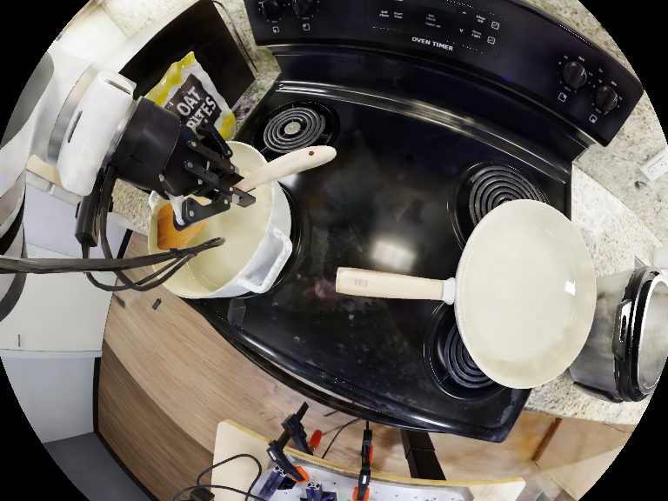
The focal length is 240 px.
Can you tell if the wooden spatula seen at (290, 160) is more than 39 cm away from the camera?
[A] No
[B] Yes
A

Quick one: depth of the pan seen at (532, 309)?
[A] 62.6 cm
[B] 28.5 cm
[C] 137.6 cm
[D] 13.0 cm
B

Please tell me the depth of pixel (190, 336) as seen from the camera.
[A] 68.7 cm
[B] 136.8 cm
B

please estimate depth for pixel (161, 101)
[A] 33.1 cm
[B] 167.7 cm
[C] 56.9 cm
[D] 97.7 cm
A

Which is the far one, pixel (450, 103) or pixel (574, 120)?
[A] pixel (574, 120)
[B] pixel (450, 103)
B

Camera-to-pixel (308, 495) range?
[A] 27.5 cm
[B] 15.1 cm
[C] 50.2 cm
A

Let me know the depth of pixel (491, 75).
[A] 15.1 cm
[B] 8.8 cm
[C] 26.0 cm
C

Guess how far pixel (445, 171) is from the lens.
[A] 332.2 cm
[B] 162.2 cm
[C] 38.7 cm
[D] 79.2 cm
C

